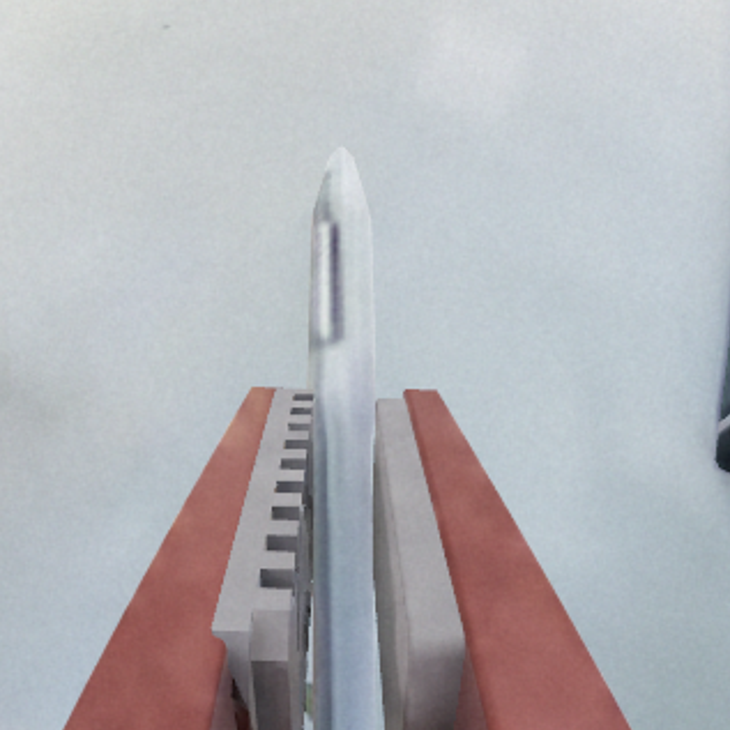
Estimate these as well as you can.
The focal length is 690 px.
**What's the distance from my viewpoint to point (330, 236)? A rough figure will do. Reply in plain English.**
Close to 9 centimeters.

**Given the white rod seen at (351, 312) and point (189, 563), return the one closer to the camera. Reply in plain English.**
Should be point (189, 563).

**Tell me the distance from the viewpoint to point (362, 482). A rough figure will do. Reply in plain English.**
Somewhere near 7 centimeters.

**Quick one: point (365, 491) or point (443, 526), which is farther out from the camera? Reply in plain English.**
Point (365, 491).

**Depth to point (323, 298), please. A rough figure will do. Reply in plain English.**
It's about 8 centimeters away.

